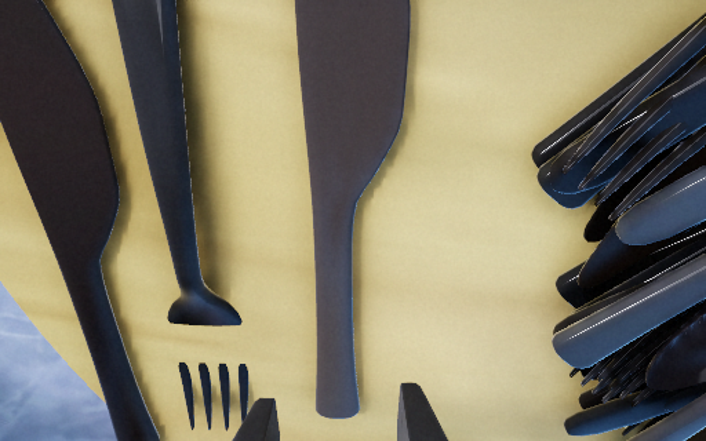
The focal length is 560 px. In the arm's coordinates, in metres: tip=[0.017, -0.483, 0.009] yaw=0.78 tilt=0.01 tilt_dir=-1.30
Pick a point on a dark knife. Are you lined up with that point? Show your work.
Dark knife: at (337, 76)
Spot straight below the gripper: (342, 263)
Error right in the picture ≈ -0.001 m
Error up in the picture ≈ 0.047 m
Picture right, in the arm's axes = (cos(yaw), sin(yaw)) = (cos(0.78), sin(0.78)) = (0.711, 0.703)
Picture up, in the arm's axes = (-sin(yaw), cos(yaw)) = (-0.703, 0.711)
Move = error right · picture right + error up · picture up = -0.001 · (0.711, 0.703) + 0.047 · (-0.703, 0.711) = (-0.034, 0.033) m
New position = tip + move = (0.017, -0.483) + (-0.034, 0.033) = (-0.017, -0.450) m
Distance to move = √((-0.034)² + 0.033²) = 0.047 m
Lined up (within 0.02 m)? 0.047 ≥ 0.02, so no
